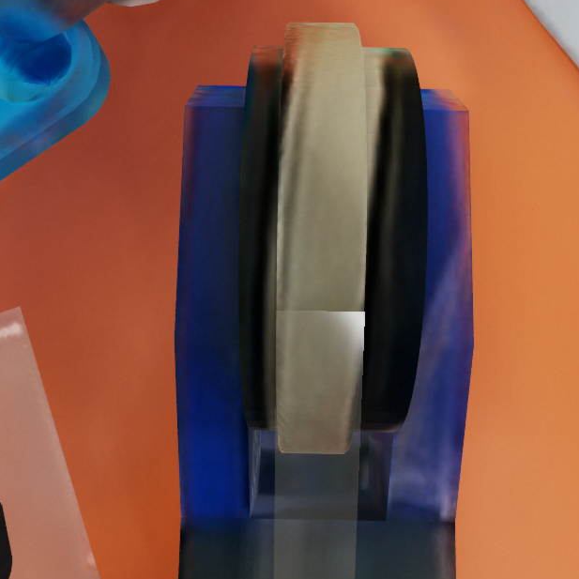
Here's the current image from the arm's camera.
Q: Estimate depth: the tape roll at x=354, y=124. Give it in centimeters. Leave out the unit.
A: 9.1
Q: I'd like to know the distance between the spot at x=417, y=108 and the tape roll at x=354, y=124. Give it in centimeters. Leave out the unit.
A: 1.2
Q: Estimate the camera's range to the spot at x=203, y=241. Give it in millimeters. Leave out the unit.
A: 124
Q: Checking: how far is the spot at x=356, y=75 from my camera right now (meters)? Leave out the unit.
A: 0.095
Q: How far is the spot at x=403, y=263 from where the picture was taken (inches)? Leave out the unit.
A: 3.7
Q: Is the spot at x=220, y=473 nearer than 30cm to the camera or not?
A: yes
